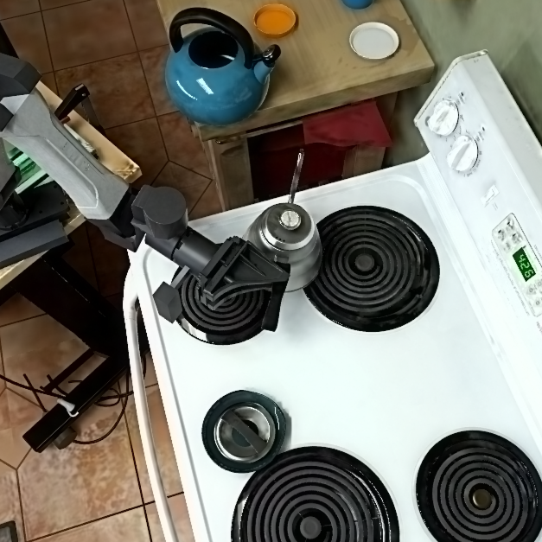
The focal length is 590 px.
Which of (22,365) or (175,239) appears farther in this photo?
(22,365)

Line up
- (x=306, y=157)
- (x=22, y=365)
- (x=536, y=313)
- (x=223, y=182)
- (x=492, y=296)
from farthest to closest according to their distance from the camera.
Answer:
(x=22, y=365), (x=306, y=157), (x=223, y=182), (x=492, y=296), (x=536, y=313)

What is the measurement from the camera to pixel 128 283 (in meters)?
1.102

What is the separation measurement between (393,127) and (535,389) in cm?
89.9

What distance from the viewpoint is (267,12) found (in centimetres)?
131.8

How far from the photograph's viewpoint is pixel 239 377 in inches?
37.40

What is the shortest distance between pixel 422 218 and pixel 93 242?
1.373 metres

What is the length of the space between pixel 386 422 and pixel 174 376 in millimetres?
351

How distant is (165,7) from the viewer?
4.395 feet

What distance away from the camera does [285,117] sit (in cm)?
124.5

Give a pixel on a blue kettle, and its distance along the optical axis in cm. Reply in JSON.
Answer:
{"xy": [205, 86], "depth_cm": 111.0}

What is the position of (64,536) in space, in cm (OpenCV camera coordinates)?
(-60.0, 77.2, 167.0)

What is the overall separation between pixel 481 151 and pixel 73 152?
1.888ft

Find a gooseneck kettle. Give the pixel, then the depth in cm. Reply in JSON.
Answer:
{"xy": [306, 270], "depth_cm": 94.3}

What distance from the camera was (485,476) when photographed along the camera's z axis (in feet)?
2.922

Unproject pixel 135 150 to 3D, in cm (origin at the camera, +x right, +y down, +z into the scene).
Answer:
(-51.1, -44.9, 228.1)

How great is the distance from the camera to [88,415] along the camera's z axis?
182.9 centimetres

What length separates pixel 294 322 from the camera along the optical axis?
990 mm

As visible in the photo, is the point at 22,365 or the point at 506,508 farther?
the point at 22,365
